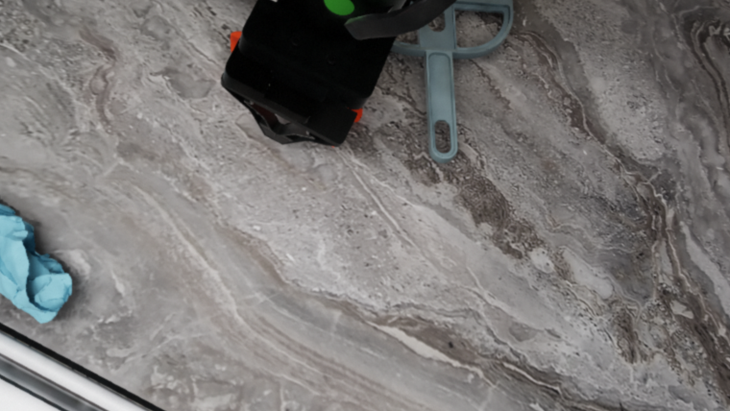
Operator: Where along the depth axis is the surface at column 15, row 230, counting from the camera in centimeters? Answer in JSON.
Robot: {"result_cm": 37.2}
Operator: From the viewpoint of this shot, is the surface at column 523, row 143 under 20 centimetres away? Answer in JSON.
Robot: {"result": false}
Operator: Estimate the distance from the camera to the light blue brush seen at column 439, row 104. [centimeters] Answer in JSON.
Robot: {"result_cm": 44.5}
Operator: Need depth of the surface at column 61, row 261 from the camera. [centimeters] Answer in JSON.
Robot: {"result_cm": 39.0}
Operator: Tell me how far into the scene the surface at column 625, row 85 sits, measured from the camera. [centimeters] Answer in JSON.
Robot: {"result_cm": 47.5}
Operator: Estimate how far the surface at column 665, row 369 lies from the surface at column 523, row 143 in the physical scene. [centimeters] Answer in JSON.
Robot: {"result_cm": 16.1}
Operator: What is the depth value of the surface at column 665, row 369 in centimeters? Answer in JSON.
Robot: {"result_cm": 40.9}
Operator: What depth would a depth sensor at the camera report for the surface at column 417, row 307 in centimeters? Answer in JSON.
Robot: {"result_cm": 40.4}
